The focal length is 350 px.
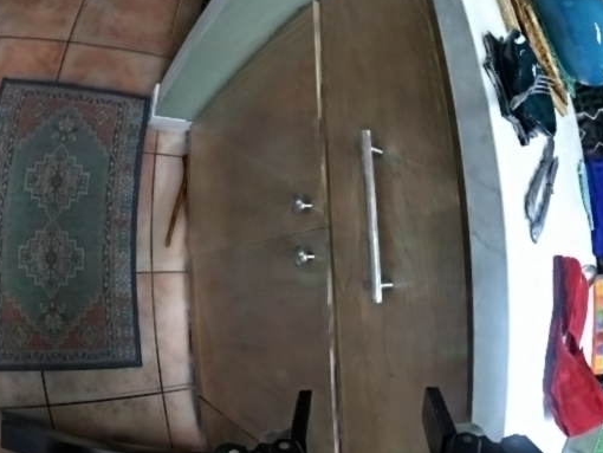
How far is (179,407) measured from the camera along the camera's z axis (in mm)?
916

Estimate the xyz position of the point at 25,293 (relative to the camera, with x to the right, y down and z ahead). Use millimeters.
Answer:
(-732, 152, 720)

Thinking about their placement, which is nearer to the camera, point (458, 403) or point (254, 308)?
point (458, 403)

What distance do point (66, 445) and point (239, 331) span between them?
549mm

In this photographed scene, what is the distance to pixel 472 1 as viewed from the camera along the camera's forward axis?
0.319 meters

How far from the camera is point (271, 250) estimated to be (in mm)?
590

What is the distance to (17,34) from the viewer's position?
2.417 feet

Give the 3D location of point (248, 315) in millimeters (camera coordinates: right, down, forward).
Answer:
(-102, 166, 649)

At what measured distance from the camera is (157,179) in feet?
3.256

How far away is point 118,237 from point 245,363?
1.724 ft

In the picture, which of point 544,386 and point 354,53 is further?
point 354,53

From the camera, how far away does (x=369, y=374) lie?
39.7 centimetres

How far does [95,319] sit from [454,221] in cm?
90.8

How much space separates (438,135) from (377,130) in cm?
8.7

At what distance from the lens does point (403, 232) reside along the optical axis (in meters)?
0.371

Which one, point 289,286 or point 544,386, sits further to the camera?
point 289,286

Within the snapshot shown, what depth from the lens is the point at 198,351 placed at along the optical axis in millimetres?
899
